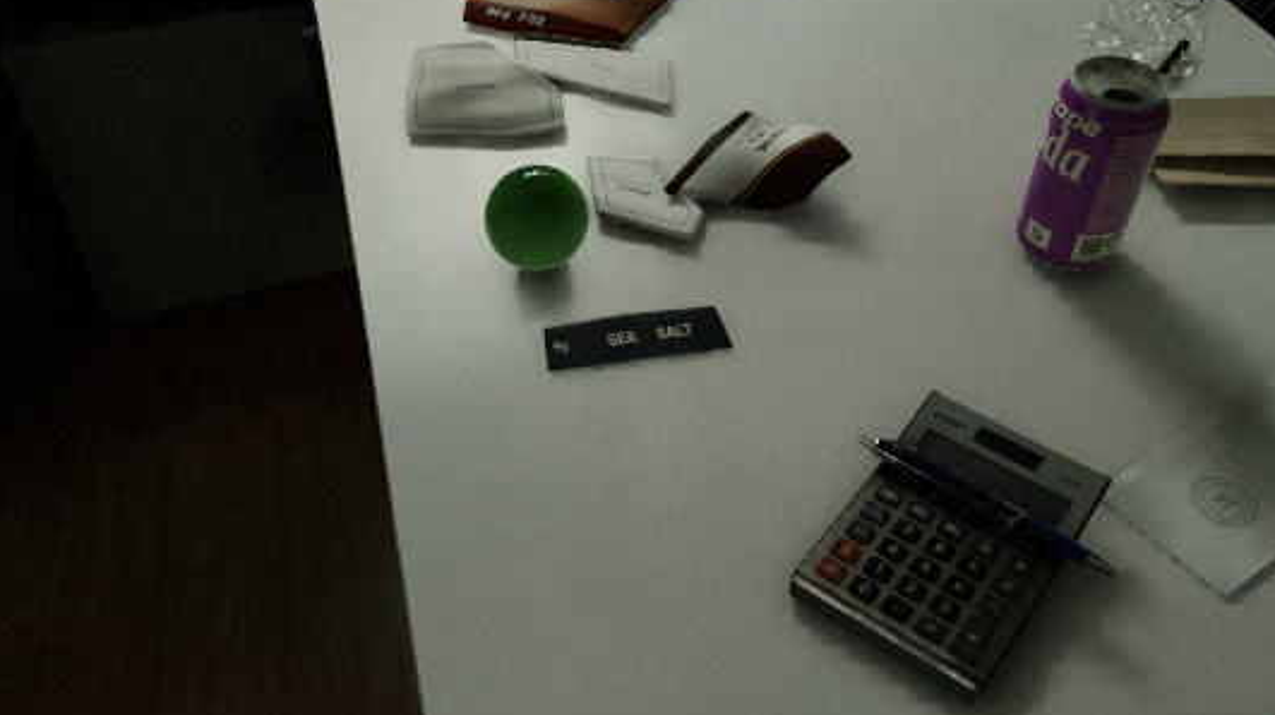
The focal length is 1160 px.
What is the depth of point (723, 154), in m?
0.79
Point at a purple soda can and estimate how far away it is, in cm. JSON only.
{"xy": [1100, 111], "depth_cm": 66.7}
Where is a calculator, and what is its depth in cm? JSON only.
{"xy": [961, 584], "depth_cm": 55.2}
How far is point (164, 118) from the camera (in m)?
1.57
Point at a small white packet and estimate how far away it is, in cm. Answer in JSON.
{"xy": [627, 190], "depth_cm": 78.3}
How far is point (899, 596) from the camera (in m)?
0.55
